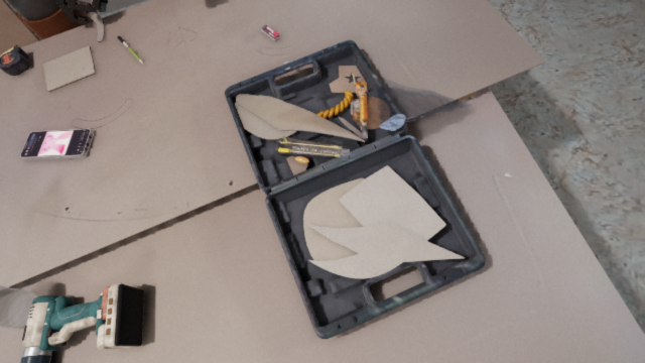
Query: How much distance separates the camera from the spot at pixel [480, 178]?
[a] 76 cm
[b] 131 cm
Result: [a] 76 cm
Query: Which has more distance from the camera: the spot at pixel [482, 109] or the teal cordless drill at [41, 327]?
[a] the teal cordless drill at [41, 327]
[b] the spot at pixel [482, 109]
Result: [b] the spot at pixel [482, 109]
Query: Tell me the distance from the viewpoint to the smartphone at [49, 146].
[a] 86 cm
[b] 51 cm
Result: [a] 86 cm
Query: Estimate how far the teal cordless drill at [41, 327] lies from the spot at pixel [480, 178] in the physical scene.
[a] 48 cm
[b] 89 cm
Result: [b] 89 cm
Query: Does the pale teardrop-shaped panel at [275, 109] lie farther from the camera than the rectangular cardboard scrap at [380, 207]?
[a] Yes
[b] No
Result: [a] Yes
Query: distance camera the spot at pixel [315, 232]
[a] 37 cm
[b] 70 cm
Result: [b] 70 cm
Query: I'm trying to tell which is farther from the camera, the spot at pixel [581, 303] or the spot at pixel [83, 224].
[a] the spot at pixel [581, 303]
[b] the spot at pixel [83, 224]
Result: [b] the spot at pixel [83, 224]
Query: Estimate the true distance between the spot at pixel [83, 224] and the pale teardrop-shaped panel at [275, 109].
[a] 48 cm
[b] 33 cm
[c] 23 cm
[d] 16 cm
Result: [a] 48 cm
